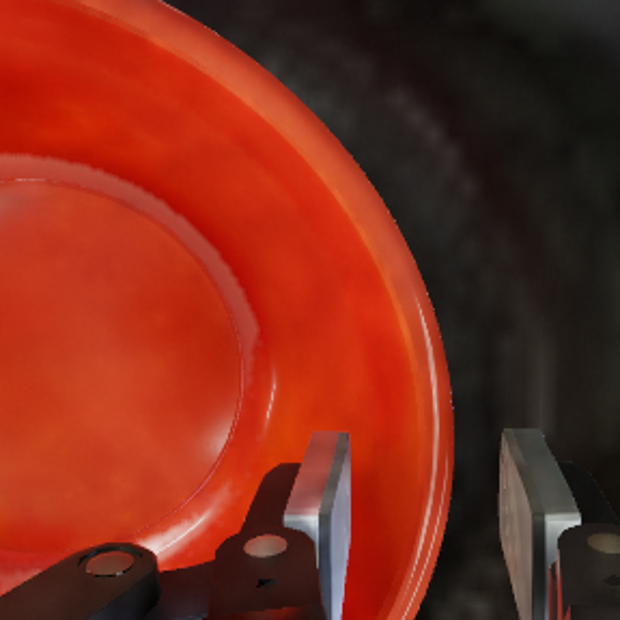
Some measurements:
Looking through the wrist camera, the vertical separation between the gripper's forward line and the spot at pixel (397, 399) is thirteen millimetres up.
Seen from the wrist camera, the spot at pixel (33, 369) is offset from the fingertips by eighty-five millimetres left.
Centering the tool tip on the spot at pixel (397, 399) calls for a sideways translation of five millimetres left.
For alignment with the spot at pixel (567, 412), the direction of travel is right.
